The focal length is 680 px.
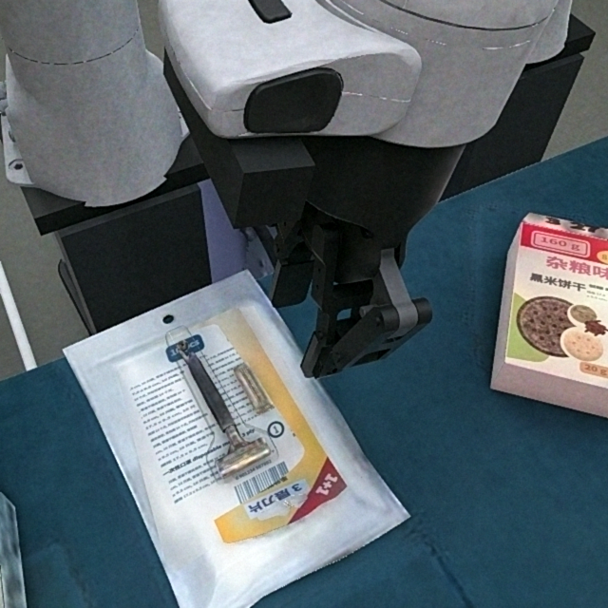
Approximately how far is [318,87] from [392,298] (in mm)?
105

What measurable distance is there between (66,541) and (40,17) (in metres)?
0.372

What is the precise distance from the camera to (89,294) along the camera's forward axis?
706 mm

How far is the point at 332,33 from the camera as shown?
211 mm

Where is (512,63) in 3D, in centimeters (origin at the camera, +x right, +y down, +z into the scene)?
(6.9, -7.9, 22.5)

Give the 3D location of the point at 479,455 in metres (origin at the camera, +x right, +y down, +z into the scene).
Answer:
(0.133, 0.115, 0.516)

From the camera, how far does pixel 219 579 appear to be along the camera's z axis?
0.451 m

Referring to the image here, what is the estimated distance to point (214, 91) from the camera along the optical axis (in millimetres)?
204

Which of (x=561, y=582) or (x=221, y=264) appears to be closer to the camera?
(x=561, y=582)

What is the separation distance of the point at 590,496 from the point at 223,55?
0.433m

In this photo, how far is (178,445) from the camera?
504 millimetres

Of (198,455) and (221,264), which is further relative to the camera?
(221,264)

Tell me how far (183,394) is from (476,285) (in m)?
0.275

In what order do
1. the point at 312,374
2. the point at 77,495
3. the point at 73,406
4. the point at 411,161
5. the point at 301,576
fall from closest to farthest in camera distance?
1. the point at 411,161
2. the point at 312,374
3. the point at 301,576
4. the point at 77,495
5. the point at 73,406

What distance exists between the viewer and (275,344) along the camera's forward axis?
55.7 centimetres

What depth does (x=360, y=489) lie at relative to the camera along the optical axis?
489mm

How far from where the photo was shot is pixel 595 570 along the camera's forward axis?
0.470m

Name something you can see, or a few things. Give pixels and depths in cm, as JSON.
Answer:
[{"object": "white plastic packet", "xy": [158, 460], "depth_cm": 49.7}, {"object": "razor blister pack", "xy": [228, 428], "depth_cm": 49.6}]
